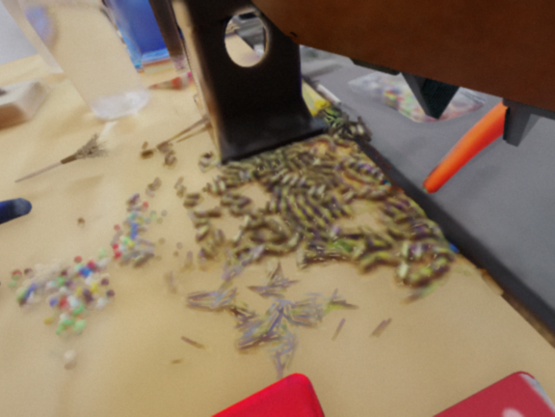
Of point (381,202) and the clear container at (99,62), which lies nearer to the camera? Point (381,202)
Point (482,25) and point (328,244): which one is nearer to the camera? Point (482,25)
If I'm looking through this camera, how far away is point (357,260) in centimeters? Approximately 13.7 centimeters
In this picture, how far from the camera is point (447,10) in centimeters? Approximately 6.2 centimeters
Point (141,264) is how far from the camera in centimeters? Approximately 15.1 centimeters
